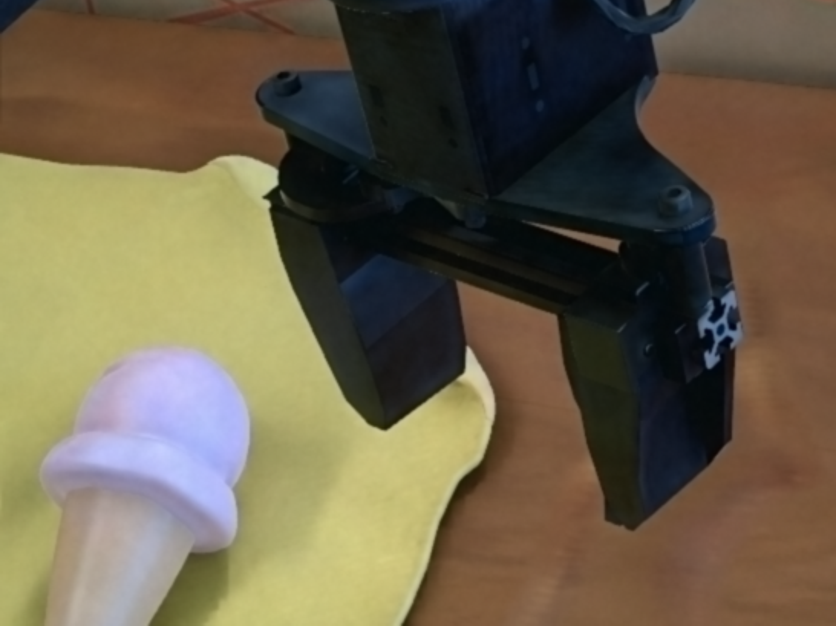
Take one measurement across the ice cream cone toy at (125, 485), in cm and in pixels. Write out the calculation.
Real size: about 3.9 cm
Edge pixels: (42, 485), (234, 485)
Size in the image = 234 - 42 = 192 px
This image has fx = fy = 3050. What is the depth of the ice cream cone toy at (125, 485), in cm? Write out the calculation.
Distance = focal length * real size / size in the image = 3050 * 3.9 / 192 = 62.0 cm
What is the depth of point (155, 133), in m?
0.747
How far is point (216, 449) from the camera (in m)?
0.619
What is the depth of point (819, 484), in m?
0.611
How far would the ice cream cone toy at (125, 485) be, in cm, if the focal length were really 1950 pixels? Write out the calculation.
Distance = focal length * real size / size in the image = 1950 * 3.9 / 192 = 39.6 cm
